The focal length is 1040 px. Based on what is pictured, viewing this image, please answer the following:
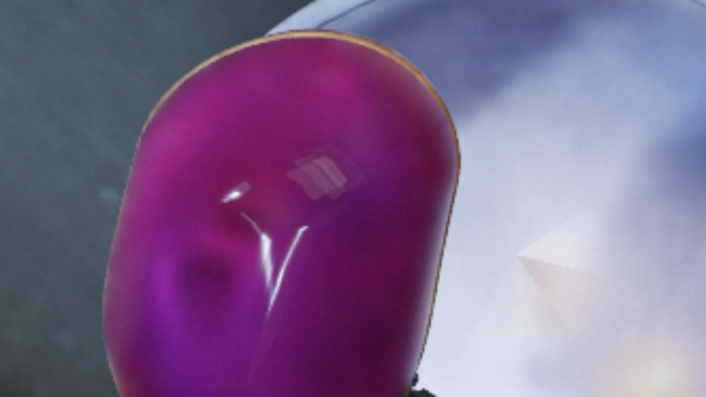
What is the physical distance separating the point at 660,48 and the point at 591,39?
1.1 centimetres

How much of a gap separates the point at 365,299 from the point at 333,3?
64mm

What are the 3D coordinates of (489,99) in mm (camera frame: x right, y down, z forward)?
(25, -18, 198)

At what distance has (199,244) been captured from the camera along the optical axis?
0.304 feet

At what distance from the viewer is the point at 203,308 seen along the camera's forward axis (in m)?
0.094

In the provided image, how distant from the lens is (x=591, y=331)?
20.8cm

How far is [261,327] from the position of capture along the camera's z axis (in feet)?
0.306

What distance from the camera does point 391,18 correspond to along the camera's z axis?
0.176 metres

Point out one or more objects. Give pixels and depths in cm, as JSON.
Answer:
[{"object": "purple toy eggplant", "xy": [246, 171], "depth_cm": 9.1}]

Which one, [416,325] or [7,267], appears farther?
[7,267]

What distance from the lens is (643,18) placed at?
173mm

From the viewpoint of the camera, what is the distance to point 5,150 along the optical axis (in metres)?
0.224

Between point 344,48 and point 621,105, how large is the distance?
0.106 meters

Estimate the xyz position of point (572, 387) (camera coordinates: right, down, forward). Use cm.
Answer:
(4.4, 3.8, 21.1)

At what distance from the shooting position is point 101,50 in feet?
0.702

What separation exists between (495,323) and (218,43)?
7.9 cm
